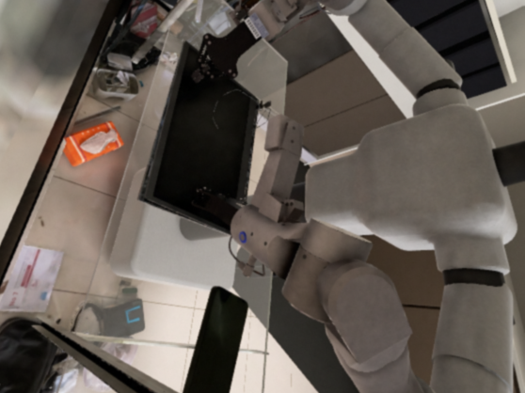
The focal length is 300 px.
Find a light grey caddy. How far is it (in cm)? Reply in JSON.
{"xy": [101, 78], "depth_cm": 134.8}
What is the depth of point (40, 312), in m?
1.042
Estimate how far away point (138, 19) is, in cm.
121.0
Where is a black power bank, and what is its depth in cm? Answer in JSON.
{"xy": [229, 322], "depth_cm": 47.8}
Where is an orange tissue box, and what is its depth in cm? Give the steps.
Pixel: (73, 149)
Opposite edges: (85, 128), (97, 156)
Size in the image = √((97 − 85)² + (156 − 128)²) = 30 px
Physical size ≈ 12.4 cm
Depth = focal length × physical size ÷ size in the image = 300 × 12.4 ÷ 30 = 124.0 cm
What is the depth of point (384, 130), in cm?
65.4
